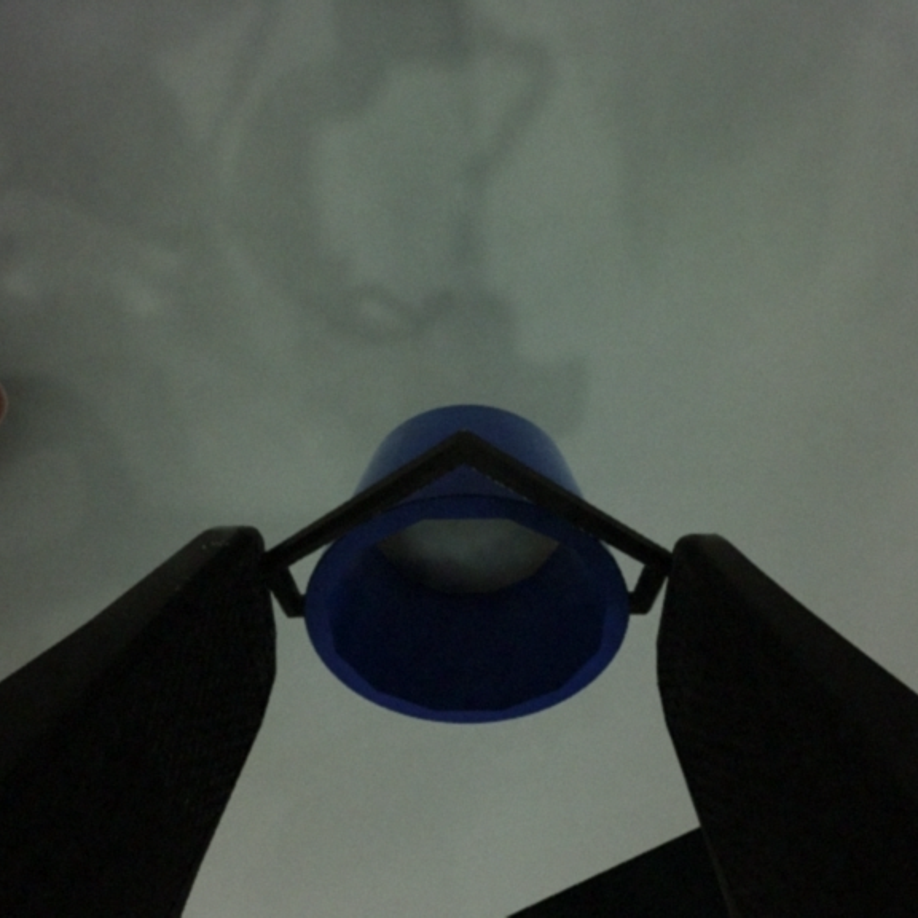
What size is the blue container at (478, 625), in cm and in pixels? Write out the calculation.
True size ≈ 4.5 cm
Edge pixels: (353, 691), (572, 472)
Size in the image = sqrt((572 - 353)^2 + (691 - 472)^2) = 310 px
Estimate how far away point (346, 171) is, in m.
0.128
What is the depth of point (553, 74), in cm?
13.3
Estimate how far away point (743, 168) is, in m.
0.157
